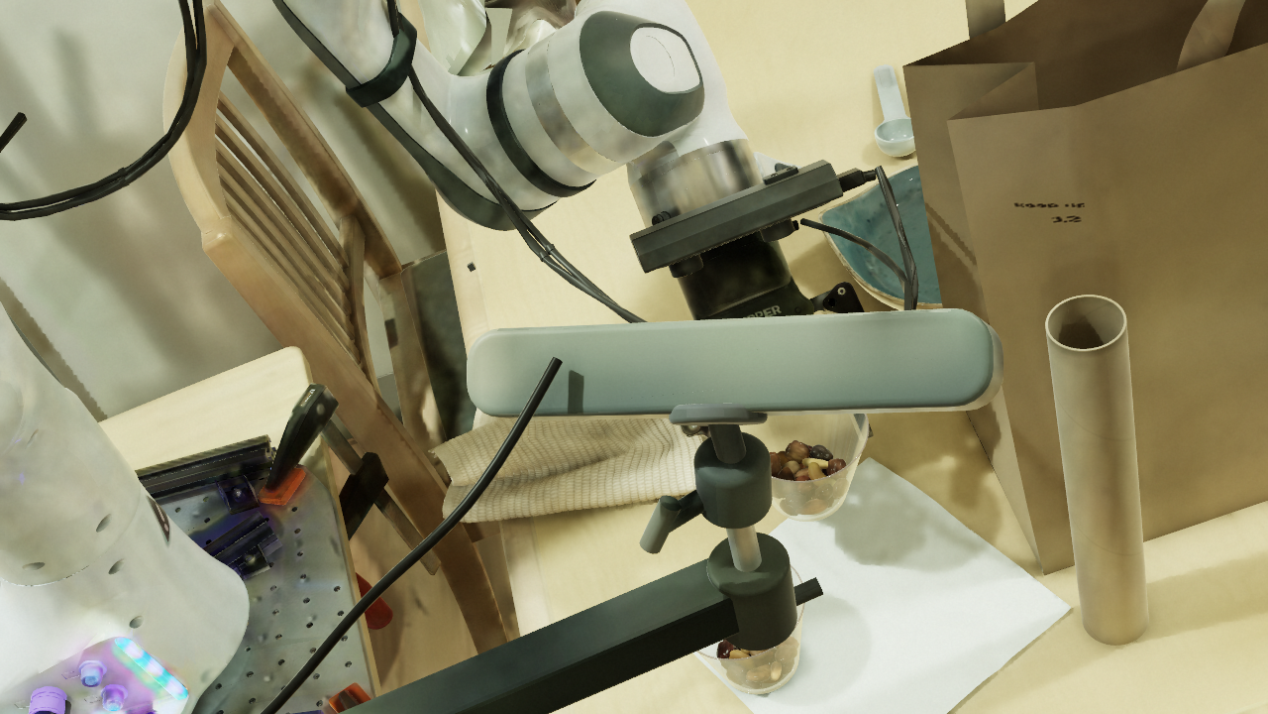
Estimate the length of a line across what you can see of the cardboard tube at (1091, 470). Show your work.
Real size ≈ 4.2 cm
Opposite edges: (1064, 474), (1137, 465)
Size in pixels = sqrt((1137 - 1064)^2 + (474 - 465)^2) = 74 px
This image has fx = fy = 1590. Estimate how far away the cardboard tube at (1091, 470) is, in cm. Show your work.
Depth = focal length * real size / size in pixels = 1590 * 4.2 / 74 = 90.2 cm
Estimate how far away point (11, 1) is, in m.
1.94
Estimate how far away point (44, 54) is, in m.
2.00
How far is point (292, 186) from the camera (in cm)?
183.4
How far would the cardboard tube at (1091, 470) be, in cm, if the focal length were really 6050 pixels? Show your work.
Depth = focal length * real size / size in pixels = 6050 * 4.2 / 74 = 343.4 cm
